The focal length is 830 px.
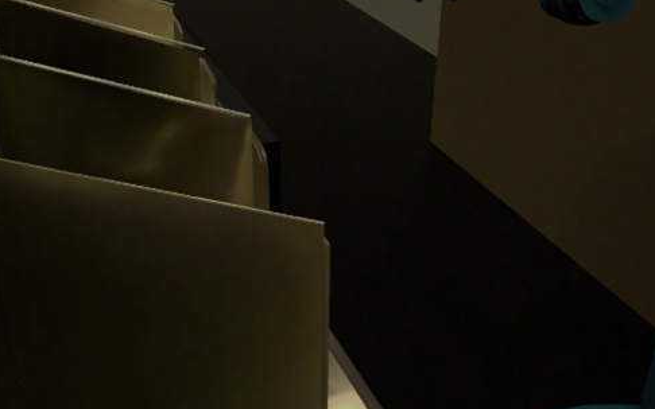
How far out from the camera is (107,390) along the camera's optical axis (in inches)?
10.31

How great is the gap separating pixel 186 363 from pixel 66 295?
0.048 m

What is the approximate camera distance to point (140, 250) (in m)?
0.243

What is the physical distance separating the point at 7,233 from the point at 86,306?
34 millimetres

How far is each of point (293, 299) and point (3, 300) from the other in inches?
3.55

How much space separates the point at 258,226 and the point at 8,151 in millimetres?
127

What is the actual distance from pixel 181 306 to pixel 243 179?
0.357 feet

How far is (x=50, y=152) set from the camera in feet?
1.061

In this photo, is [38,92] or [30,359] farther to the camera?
[38,92]

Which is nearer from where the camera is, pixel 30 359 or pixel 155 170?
pixel 30 359

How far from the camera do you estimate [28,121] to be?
315mm

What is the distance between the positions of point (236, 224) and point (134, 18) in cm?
30.4

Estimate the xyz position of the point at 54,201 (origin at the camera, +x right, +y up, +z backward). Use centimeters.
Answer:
(-7.7, 0.1, -22.8)

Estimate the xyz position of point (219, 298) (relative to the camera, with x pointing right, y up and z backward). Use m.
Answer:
(-0.034, -0.030, -0.259)

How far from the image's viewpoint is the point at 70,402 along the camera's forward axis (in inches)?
10.22

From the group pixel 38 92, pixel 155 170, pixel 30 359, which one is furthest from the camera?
pixel 155 170

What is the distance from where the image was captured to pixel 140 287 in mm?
248

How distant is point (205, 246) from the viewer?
0.249 meters

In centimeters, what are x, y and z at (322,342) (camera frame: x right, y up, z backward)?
(-0.2, -4.7, -28.2)

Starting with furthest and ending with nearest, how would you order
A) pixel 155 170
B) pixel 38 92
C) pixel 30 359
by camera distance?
pixel 155 170
pixel 38 92
pixel 30 359

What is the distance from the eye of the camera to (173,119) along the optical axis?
1.094 feet

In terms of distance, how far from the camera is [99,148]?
0.329m
